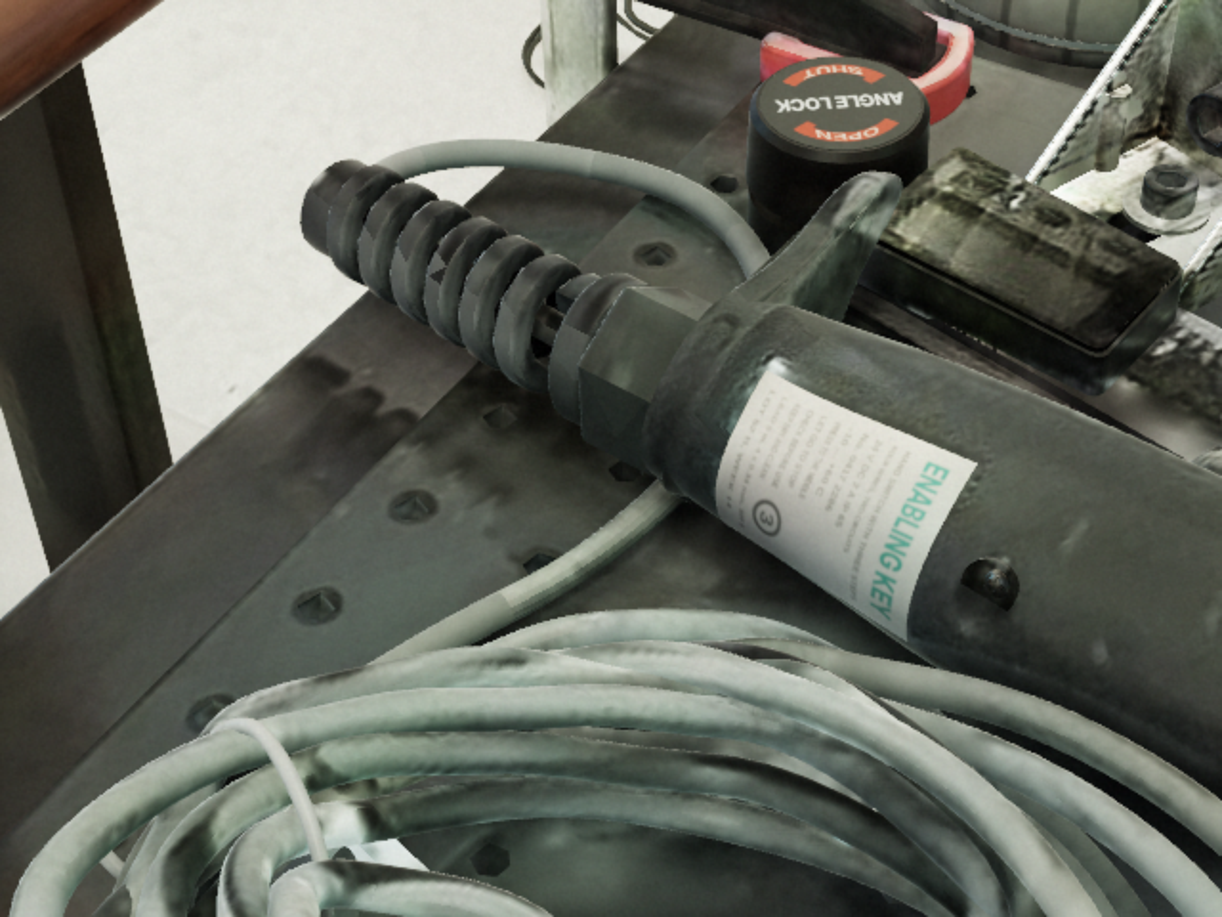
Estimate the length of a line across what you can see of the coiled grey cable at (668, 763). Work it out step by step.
Physical size ≈ 13.1 cm
Edge pixels: (148, 763), (1168, 763)
Size in the image = 1168 - 148 = 1020 px
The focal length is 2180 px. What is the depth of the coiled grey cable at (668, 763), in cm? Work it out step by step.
Distance from the camera = focal length · physical size / size in the image = 2180 · 13.1 / 1020 = 28.0 cm
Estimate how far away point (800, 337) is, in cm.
32.7
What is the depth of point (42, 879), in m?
0.229
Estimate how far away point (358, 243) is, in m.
0.377
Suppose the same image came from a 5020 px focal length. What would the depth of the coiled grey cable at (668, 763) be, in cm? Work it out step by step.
Distance from the camera = focal length · physical size / size in the image = 5020 · 13.1 / 1020 = 64.5 cm
